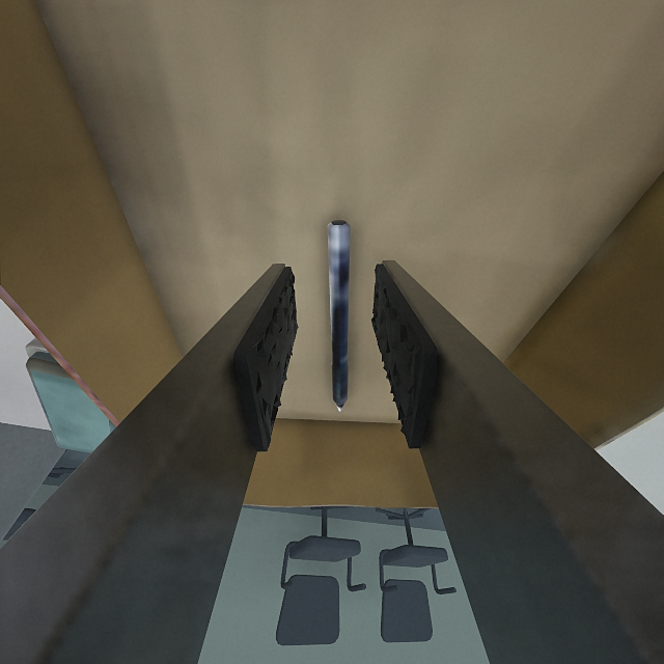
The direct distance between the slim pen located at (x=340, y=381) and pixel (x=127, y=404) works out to 11.5 centimeters.
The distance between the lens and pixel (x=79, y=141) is 9.5 centimeters.
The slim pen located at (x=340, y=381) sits 18.4 centimeters from the camera.
